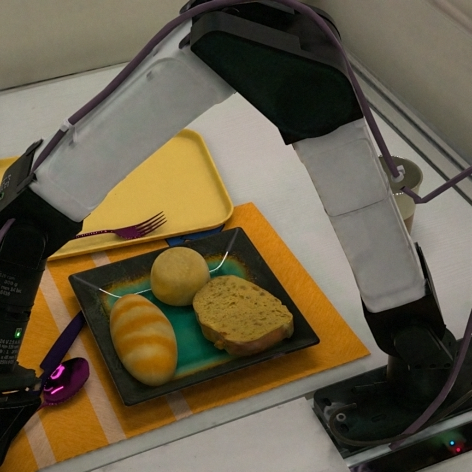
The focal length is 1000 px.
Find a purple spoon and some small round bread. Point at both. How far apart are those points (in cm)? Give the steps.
Purple spoon: pixel (69, 380), depth ~ 100.0 cm
Small round bread: pixel (174, 287), depth ~ 105.4 cm
Difference across the image ~ 13.6 cm
Depth difference = 105.4 - 100.0 = 5.4 cm
Total distance = sqrt(difference across the image**2 + depth difference**2) = sqrt(13.6**2 + 5.4**2) = 14.6 cm
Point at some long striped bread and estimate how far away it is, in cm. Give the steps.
Location: (144, 351)
Opposite edges: (115, 349), (173, 330)
Size in pixels = sqrt((173 - 115)**2 + (349 - 330)**2) = 61 px
Actual size ~ 6.1 cm
Distance from the camera = focal length * actual size / size in pixels = 1000 * 6.1 / 61 = 100.0 cm
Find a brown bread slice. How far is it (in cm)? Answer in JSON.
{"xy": [247, 316], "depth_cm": 101.7}
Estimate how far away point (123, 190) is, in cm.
125.2
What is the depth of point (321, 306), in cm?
107.8
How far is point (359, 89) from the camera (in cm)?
75.8
